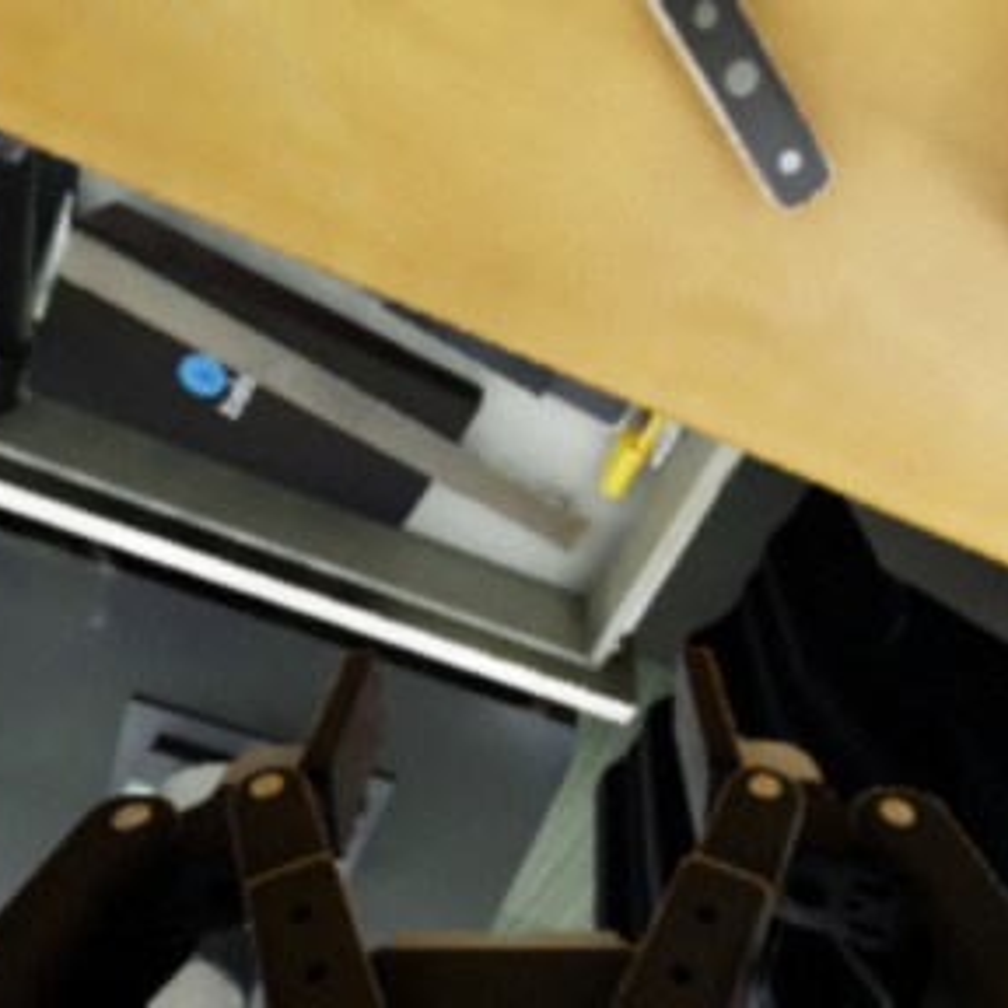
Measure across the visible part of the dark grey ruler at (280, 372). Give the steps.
Actual size ~ 30.1 cm
Edges: (63, 248), (576, 541)
Apparent size = sqrt((576 - 63)**2 + (541 - 248)**2) = 591 px
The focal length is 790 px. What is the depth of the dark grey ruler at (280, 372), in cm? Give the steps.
Distance = focal length * actual size / apparent size = 790 * 30.1 / 591 = 40.2 cm
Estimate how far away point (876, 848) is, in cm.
11.4
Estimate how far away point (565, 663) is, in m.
0.473
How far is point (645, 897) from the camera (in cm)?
138.7
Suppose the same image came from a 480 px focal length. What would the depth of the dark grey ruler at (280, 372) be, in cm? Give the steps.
Distance = focal length * actual size / apparent size = 480 * 30.1 / 591 = 24.4 cm
